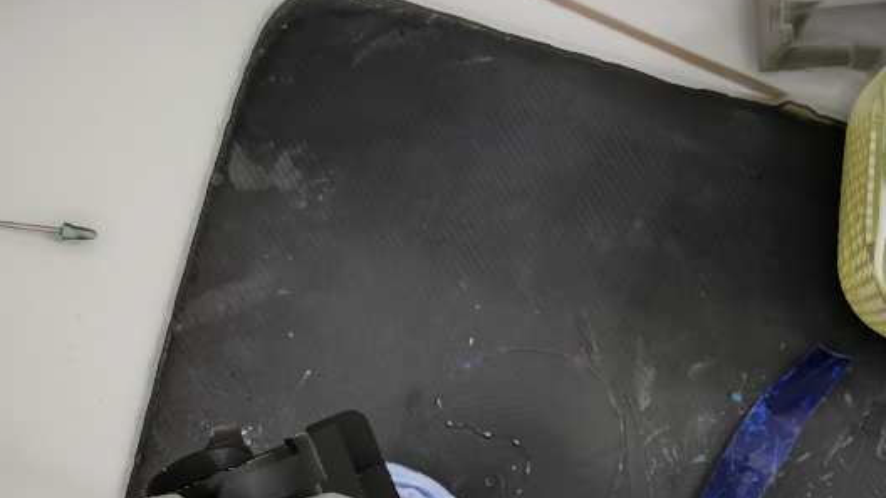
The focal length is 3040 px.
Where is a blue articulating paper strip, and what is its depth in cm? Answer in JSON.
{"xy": [755, 448], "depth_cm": 115.8}
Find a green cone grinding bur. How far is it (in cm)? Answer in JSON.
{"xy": [74, 232], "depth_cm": 114.6}
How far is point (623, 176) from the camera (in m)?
1.166
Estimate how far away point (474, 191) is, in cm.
116.1
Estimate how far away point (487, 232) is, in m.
1.160
